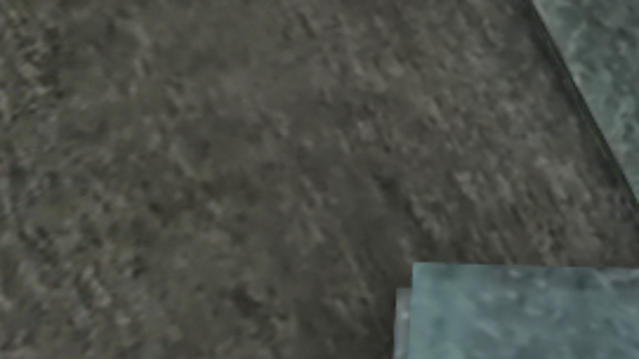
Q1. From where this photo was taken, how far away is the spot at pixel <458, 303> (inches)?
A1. 14.0 inches

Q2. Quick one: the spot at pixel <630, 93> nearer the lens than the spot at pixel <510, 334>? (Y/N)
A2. N

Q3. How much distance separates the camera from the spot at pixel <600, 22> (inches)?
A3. 16.9 inches

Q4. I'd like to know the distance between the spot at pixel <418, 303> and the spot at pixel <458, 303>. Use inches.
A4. 0.4 inches

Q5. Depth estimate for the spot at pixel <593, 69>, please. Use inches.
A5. 16.6 inches

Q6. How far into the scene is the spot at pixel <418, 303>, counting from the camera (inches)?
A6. 14.1 inches

